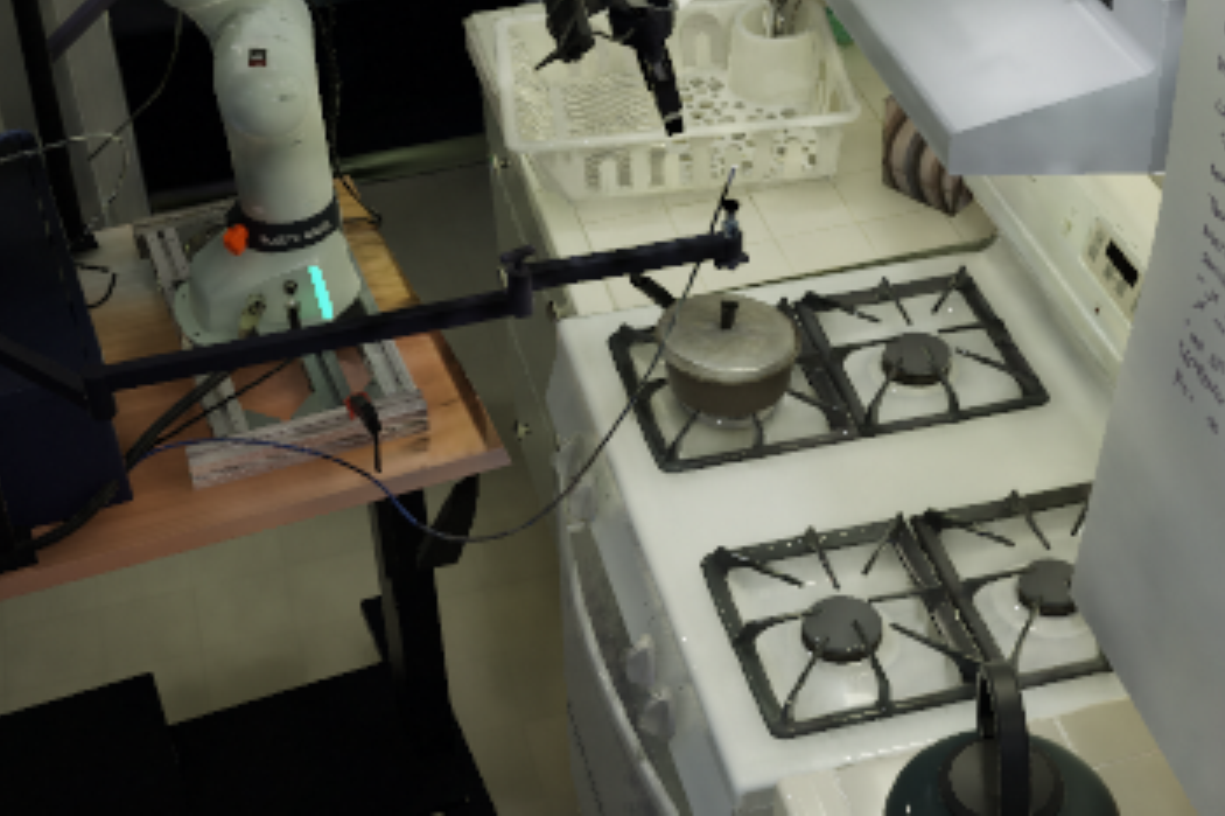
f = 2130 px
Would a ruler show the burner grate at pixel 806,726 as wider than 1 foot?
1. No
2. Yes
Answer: 1
